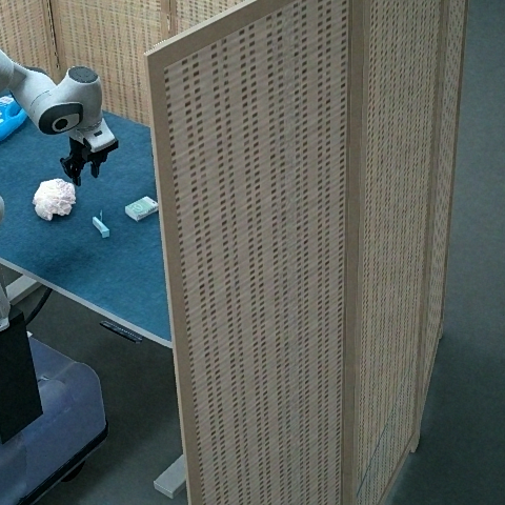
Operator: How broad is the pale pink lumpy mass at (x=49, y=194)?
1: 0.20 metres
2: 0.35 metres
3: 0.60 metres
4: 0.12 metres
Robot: 4
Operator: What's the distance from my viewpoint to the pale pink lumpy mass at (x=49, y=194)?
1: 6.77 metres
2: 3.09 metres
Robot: 2
